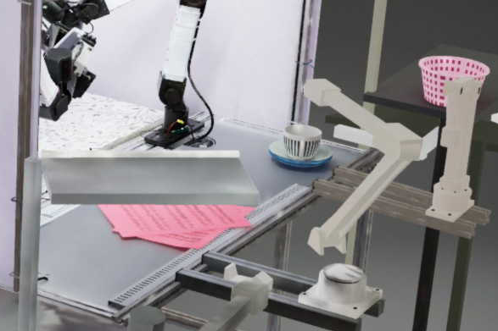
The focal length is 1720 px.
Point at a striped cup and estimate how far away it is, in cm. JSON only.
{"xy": [295, 135], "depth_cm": 414.6}
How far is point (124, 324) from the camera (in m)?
3.297
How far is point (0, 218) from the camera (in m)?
3.369
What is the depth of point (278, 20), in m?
4.338
